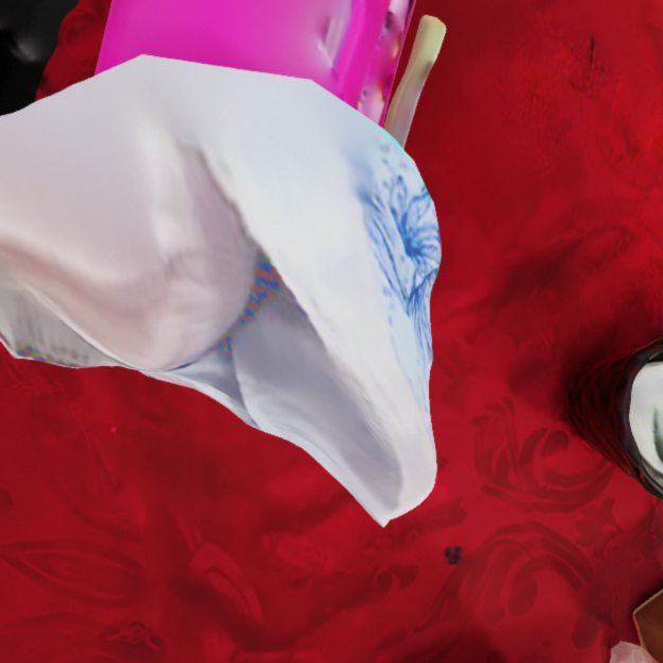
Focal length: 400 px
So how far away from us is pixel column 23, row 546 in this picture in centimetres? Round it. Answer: 28 centimeters
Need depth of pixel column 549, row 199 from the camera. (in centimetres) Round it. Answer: 39 centimeters
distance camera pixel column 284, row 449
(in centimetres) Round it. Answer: 33 centimeters
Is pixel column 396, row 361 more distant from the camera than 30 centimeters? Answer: no
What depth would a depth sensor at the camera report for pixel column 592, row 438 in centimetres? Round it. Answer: 37 centimeters
